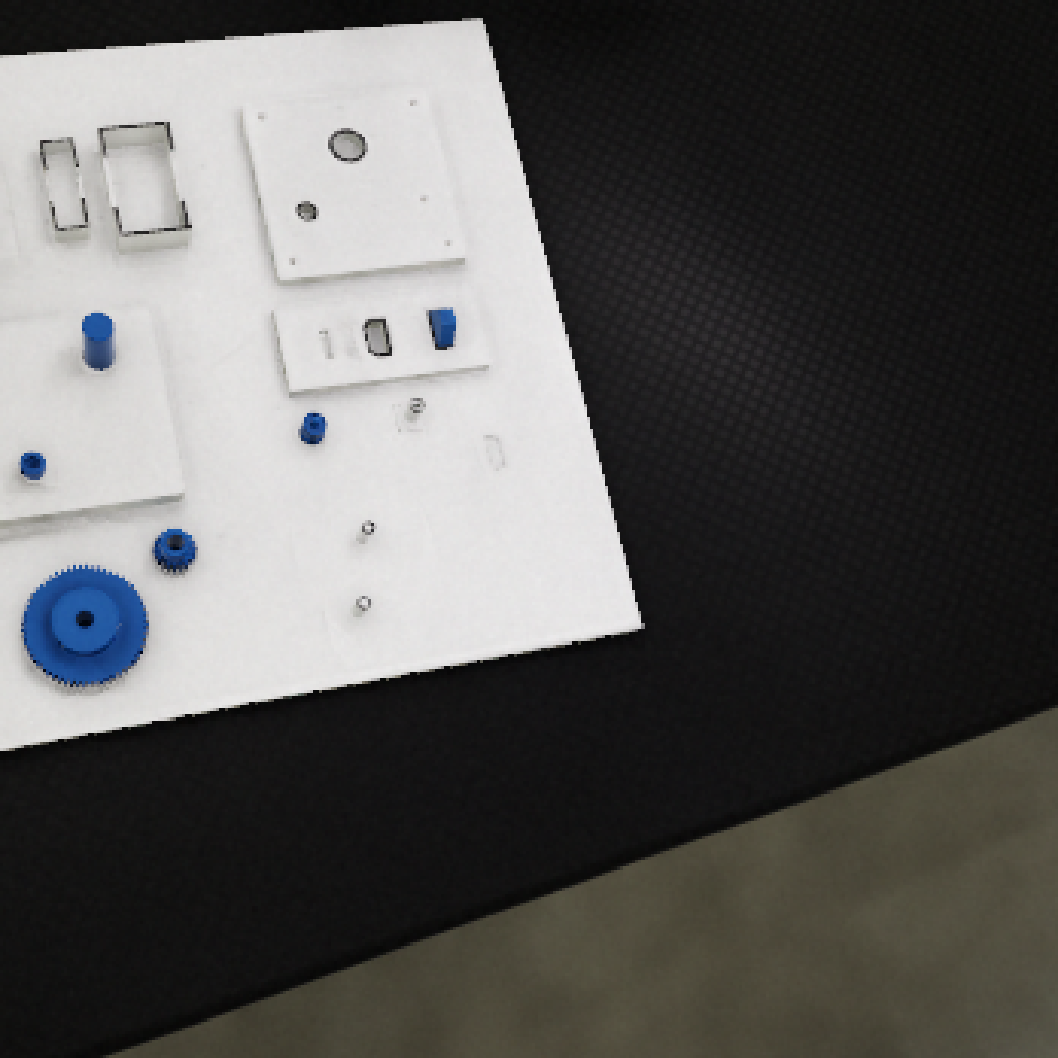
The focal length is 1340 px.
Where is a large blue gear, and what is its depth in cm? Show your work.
Pixel: (92, 646)
Endpoints: (30, 654), (140, 599)
Size in pixels = sqrt((140 - 30)^2 + (654 - 599)^2) = 123 px
Real size ≈ 6.0 cm
Depth = focal length * real size / size in pixels = 1340 * 6.0 / 123 = 65.4 cm
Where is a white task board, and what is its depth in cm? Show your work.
Pixel: (150, 165)
Endpoints: (156, 45), (279, 699)
Size in pixels = sqrt((279 - 156)^2 + (699 - 45)^2) = 665 px
Real size ≈ 38.2 cm
Depth = focal length * real size / size in pixels = 1340 * 38.2 / 665 = 77.0 cm
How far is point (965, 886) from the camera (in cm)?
153.7
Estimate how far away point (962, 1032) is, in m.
1.494
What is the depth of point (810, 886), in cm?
150.4
